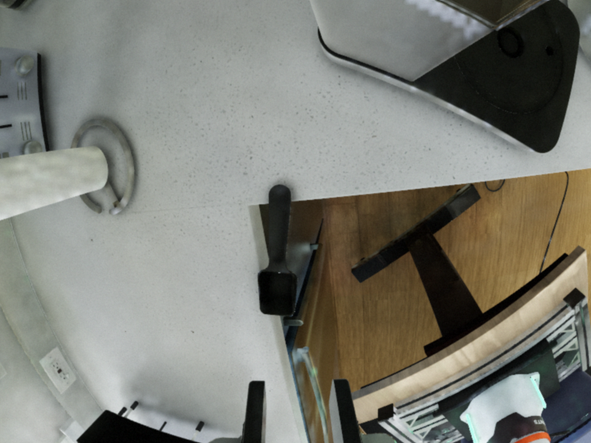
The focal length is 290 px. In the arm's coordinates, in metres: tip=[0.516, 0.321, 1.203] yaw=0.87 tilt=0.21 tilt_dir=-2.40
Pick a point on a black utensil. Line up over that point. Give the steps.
Black utensil: at (272, 291)
Where the gripper would land: (344, 149)
Error right in the image ≈ -0.066 m
Error up in the image ≈ -0.088 m
Image right, in the arm's axes = (cos(yaw), sin(yaw)) = (cos(0.87), sin(0.87)) = (0.645, 0.764)
Image up, in the arm's axes = (-sin(yaw), cos(yaw)) = (-0.764, 0.645)
Move = error right * image right + error up * image up = -0.066 * (0.645, 0.764) + (-0.088) * (-0.764, 0.645) = (0.025, -0.107) m
New position = tip + move = (0.516, 0.321) + (0.025, -0.107) = (0.541, 0.214) m
Length of the move = sqrt(0.025^2 + (-0.107)^2) = 0.110 m
Lined up before moving (within 0.02 m)? 0.110 >= 0.02, so no
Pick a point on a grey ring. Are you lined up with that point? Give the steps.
Grey ring: at (127, 192)
Where the gripper would land: (344, 149)
Error right in the image ≈ -0.261 m
Error up in the image ≈ 0.021 m, after correcting for the viewing angle (in raw pixels, the point is below the landing spot)
Image right, in the arm's axes = (cos(yaw), sin(yaw)) = (cos(0.87), sin(0.87)) = (0.645, 0.764)
Image up, in the arm's axes = (-sin(yaw), cos(yaw)) = (-0.764, 0.645)
Move = error right * image right + error up * image up = -0.261 * (0.645, 0.764) + 0.021 * (-0.764, 0.645) = (-0.184, -0.186) m
New position = tip + move = (0.516, 0.321) + (-0.184, -0.186) = (0.332, 0.135) m
Length of the move = sqrt((-0.184)^2 + (-0.186)^2) = 0.262 m
Lined up (within 0.02 m)? 0.262 >= 0.02, so no
